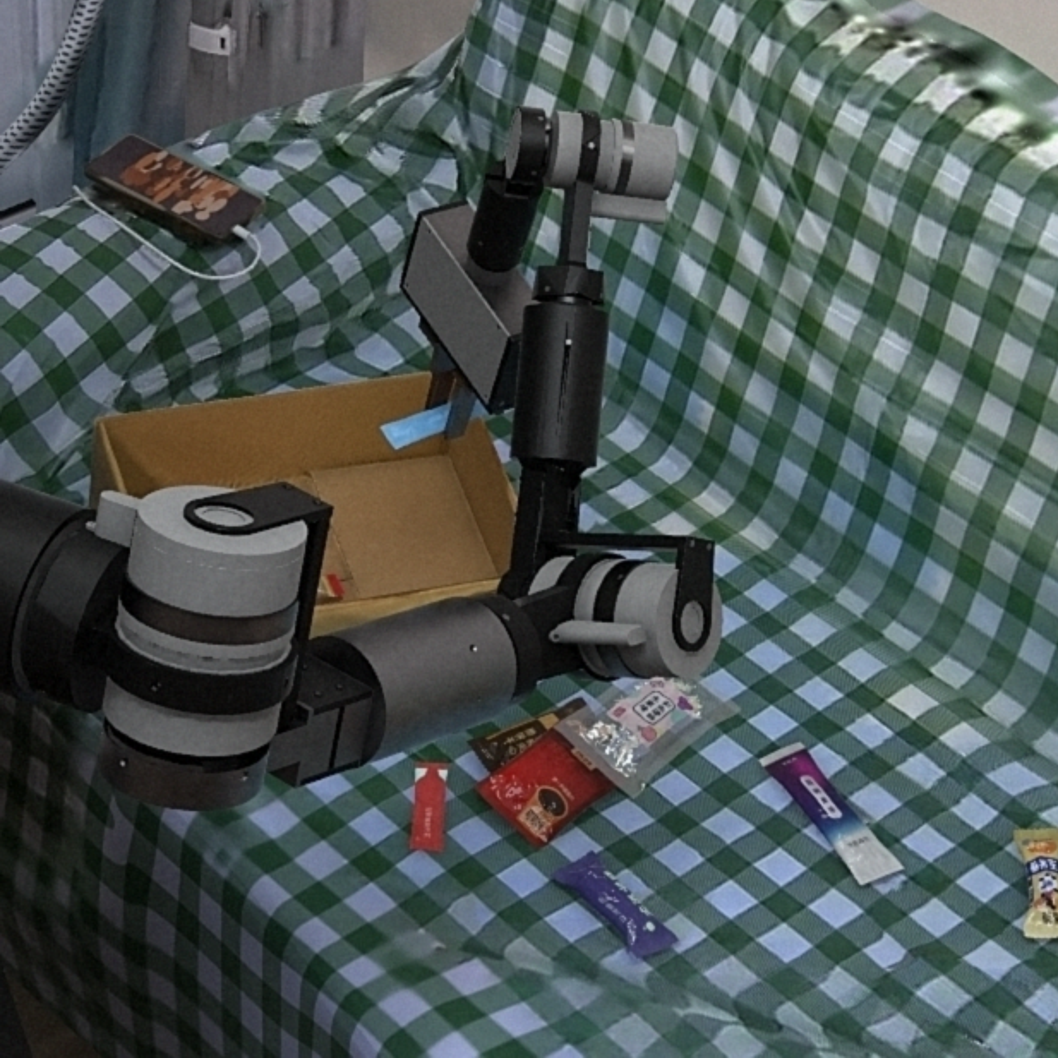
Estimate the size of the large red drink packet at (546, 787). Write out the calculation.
Real span ≈ 6.9 cm
Edge pixels: (519, 754), (572, 819)
Span in pixels = √((572 - 519)² + (819 - 754)²) = 84 px
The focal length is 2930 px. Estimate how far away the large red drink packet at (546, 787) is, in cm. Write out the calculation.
Distance = focal length · real span / span in pixels = 2930 · 6.9 / 84 = 240.7 cm
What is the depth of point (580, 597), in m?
1.998
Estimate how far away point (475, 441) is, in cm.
251.4
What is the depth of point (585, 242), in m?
2.080
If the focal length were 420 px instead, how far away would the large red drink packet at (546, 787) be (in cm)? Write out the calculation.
Distance = focal length · real span / span in pixels = 420 · 6.9 / 84 = 34.5 cm
